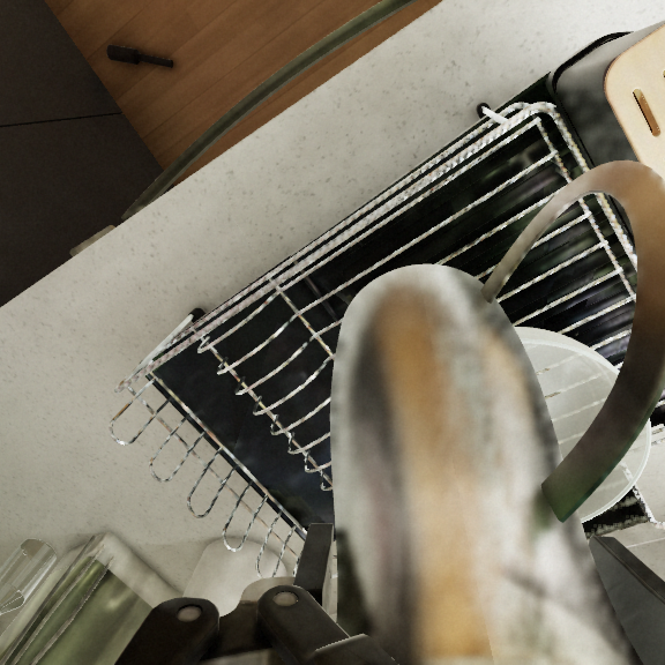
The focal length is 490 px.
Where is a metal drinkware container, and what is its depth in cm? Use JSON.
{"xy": [449, 533], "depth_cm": 10.8}
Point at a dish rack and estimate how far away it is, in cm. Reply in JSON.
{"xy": [268, 370], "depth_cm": 49.1}
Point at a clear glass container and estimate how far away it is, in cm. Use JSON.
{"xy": [34, 567], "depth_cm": 73.4}
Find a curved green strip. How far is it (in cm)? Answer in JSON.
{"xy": [256, 95], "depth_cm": 49.9}
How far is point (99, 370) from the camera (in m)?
0.591
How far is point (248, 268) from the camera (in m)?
0.500
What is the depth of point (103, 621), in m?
0.681
